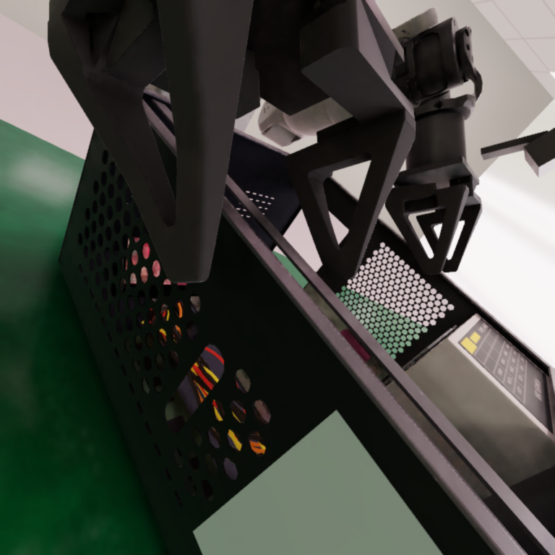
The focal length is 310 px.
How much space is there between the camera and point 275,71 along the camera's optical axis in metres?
0.142

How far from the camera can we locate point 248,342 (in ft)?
0.427

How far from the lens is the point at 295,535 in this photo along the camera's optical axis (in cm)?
11.7

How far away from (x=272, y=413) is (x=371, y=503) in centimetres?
4.4

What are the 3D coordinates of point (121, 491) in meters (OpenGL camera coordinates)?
(-0.096, -0.131, -0.191)

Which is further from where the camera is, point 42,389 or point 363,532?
point 42,389

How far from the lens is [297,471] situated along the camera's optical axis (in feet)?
0.378

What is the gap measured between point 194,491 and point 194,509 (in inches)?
1.27

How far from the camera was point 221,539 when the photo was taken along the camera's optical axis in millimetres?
145

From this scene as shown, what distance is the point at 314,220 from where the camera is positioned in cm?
16.5

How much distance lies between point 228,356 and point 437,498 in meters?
0.088

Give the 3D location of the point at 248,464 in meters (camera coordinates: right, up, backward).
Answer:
(-0.012, -0.080, -0.132)

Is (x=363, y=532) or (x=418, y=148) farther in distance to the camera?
(x=418, y=148)

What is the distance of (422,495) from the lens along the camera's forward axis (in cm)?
8.8

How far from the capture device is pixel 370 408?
0.097 m

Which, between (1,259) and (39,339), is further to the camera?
(1,259)

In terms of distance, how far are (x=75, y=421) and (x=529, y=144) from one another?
40.8 centimetres
